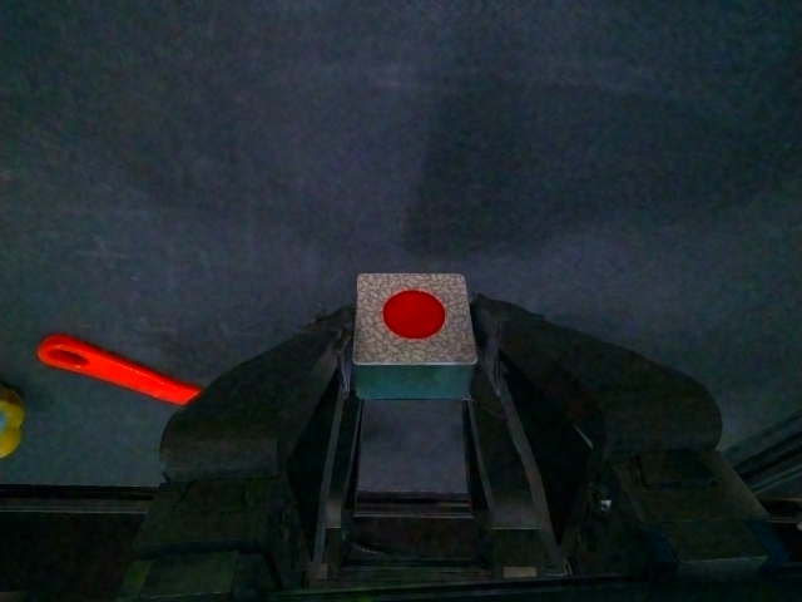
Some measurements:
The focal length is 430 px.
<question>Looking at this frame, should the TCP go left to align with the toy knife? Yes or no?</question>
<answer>Yes</answer>
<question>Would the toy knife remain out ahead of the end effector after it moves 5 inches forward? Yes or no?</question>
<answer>No</answer>
